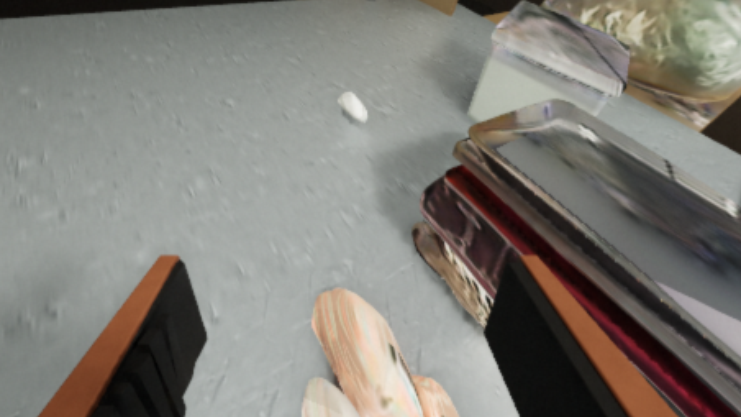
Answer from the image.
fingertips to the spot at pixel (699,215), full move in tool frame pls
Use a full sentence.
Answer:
It's 14.2 in to the right, 5.2 in down and 8.8 in forward.
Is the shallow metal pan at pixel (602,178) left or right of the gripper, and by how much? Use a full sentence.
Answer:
The lateral move that lines the hand up with the shallow metal pan is 11.1 in to the right.
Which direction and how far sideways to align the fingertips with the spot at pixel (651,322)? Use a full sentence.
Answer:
The side-to-side move that centers the gripper on the spot at pixel (651,322) is 9.2 in to the right.
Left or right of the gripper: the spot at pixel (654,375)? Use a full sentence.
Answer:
From the hand's current position, the spot at pixel (654,375) is to the right.
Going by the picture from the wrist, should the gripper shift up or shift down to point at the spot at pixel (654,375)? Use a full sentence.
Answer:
Per the wrist feed, pointing the jaws at the spot at pixel (654,375) needs a move down.
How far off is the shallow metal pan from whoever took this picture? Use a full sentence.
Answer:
Along the camera's viewing axis, the shallow metal pan is 14.5 in out.
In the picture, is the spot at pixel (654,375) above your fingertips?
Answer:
No.
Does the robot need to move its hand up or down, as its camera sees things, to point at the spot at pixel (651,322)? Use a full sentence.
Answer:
For pointing at the spot at pixel (651,322), the required shift in the wrist image is down.
